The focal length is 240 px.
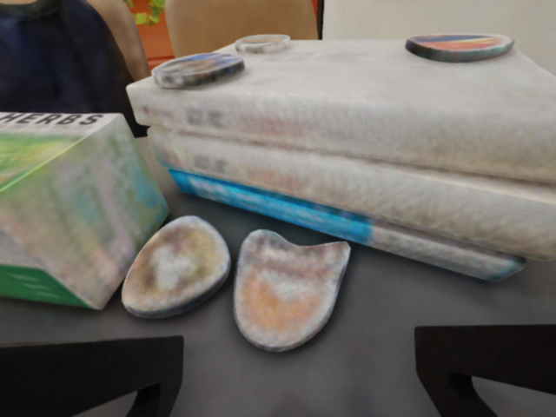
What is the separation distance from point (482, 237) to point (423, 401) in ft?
0.233

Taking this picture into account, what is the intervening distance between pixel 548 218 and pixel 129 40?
896 millimetres

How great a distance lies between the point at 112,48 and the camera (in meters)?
0.603

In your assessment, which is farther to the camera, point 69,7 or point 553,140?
point 69,7

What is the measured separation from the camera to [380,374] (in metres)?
0.100

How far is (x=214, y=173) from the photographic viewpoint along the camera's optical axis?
0.158m

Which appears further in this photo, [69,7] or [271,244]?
[69,7]

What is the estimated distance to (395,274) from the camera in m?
0.133

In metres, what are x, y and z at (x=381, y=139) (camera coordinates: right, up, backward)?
(0.048, 0.032, -0.112)

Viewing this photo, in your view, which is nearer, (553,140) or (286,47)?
(553,140)

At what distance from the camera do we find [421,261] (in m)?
0.137

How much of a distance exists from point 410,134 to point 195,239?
12.8 centimetres

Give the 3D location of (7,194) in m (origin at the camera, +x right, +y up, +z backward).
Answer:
(-0.094, 0.005, -0.084)

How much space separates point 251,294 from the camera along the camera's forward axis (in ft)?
0.400

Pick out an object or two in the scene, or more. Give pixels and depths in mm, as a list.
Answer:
- beige disc (188, 249): 145 mm

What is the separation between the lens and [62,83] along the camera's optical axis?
57.9cm

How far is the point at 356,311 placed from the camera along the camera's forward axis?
0.390ft
